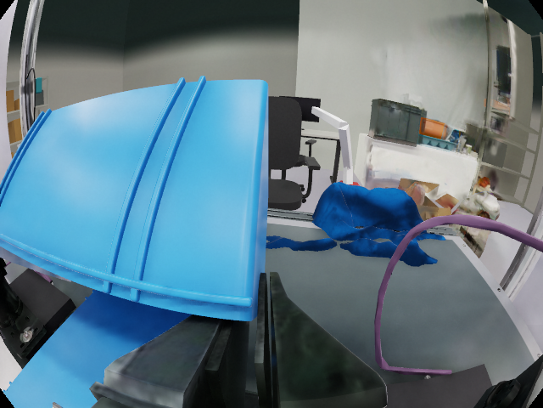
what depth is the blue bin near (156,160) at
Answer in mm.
81 millimetres or so.
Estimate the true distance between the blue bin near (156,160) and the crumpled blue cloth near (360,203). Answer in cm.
About 54 centimetres, straight-line.
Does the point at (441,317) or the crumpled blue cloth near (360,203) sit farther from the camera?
The crumpled blue cloth near (360,203) is the more distant one.
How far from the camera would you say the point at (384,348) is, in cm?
About 23 centimetres from the camera.
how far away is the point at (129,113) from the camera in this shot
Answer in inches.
Its depth is about 4 inches.
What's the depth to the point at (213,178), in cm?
Approximately 8 centimetres.
